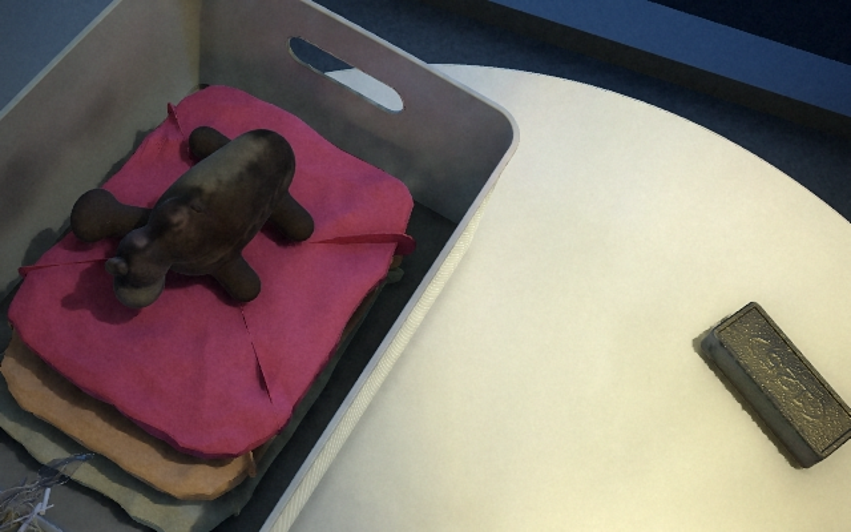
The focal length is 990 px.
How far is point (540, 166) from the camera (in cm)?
86.0
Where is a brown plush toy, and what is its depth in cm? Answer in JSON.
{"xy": [226, 213], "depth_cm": 63.8}
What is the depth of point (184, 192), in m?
0.64
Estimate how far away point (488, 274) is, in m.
0.81
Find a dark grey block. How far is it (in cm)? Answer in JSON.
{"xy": [793, 391], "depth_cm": 76.4}
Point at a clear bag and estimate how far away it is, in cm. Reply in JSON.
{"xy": [24, 520], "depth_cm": 46.3}
